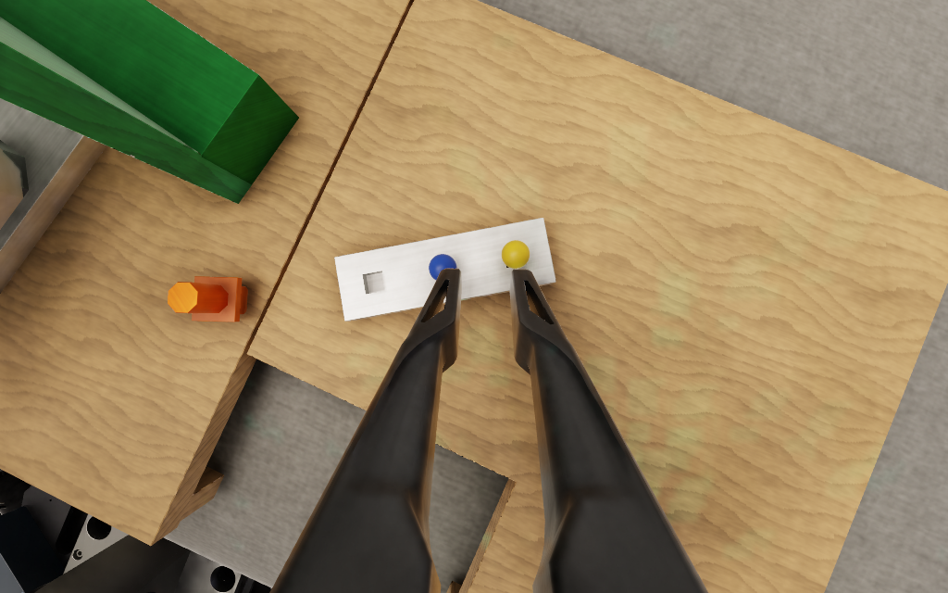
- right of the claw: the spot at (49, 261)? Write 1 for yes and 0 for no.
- 0
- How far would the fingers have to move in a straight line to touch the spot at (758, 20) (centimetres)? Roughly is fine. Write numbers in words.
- eighteen centimetres
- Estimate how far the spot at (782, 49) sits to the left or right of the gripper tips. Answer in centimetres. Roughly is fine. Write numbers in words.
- right fourteen centimetres
